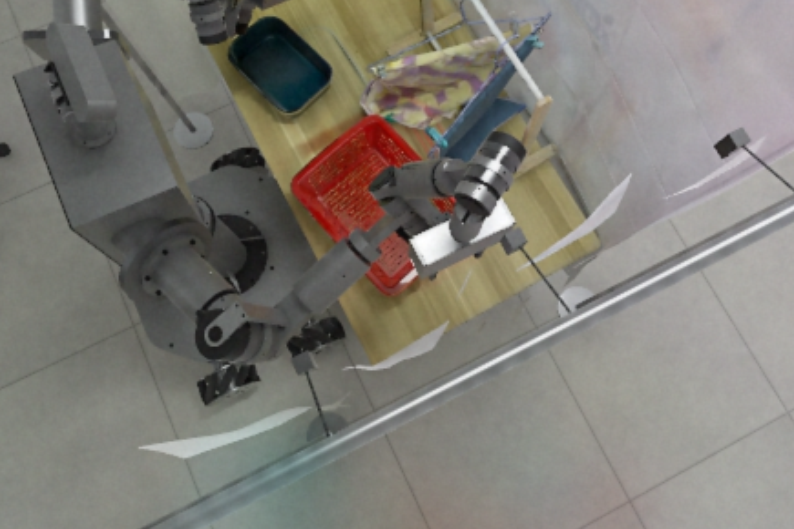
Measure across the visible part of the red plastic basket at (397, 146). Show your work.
True size ≈ 26.7 cm
Edges: (314, 217), (403, 139)
Size in the image = sqrt((403 - 314)^2 + (217 - 139)^2) = 118 px
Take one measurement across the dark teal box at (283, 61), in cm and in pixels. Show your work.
True size ≈ 16.7 cm
Edges: (256, 89), (304, 41)
Size in the image = sqrt((304 - 256)^2 + (89 - 41)^2) = 68 px
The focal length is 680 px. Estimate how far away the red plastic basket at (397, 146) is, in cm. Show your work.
Depth = focal length * true size / size in the image = 680 * 26.7 / 118 = 153.9 cm
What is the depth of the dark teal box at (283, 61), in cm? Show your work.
Depth = focal length * true size / size in the image = 680 * 16.7 / 68 = 167.0 cm
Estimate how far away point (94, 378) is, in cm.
220.7
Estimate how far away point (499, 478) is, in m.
2.14
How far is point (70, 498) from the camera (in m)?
2.11
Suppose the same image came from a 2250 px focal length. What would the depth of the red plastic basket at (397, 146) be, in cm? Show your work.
Depth = focal length * true size / size in the image = 2250 * 26.7 / 118 = 509.1 cm
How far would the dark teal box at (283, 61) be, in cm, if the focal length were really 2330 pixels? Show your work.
Depth = focal length * true size / size in the image = 2330 * 16.7 / 68 = 572.2 cm
